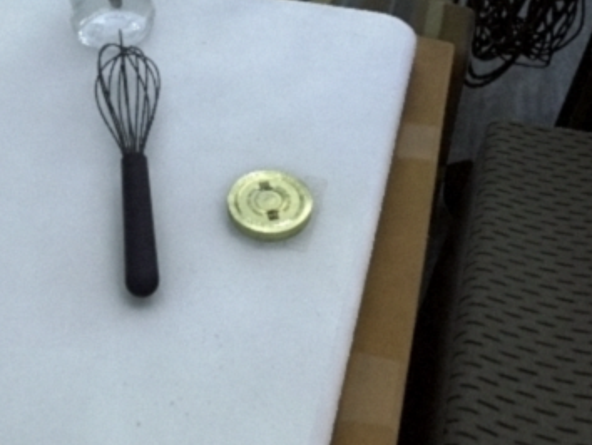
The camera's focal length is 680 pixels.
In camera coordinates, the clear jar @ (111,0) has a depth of 61.0 centimeters.
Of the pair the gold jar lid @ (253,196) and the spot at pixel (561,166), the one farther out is the spot at pixel (561,166).
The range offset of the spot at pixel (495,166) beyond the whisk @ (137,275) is 20.4 centimeters.
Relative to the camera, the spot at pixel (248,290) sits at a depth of 48.2 centimeters.
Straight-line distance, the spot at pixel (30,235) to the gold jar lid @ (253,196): 17.3 centimeters.
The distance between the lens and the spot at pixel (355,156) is 57.3 centimeters.
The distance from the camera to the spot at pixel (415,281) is 54.6 centimeters.
